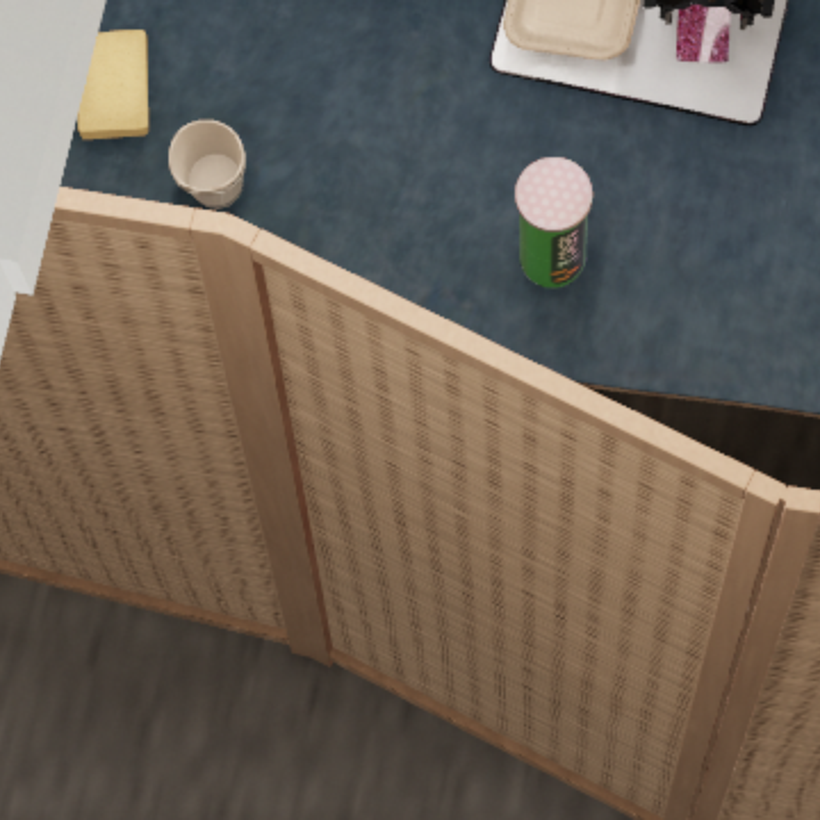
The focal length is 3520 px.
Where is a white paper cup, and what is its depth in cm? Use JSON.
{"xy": [199, 167], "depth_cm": 376.9}
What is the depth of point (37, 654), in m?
4.379
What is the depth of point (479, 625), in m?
3.708
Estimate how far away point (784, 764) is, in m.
3.722
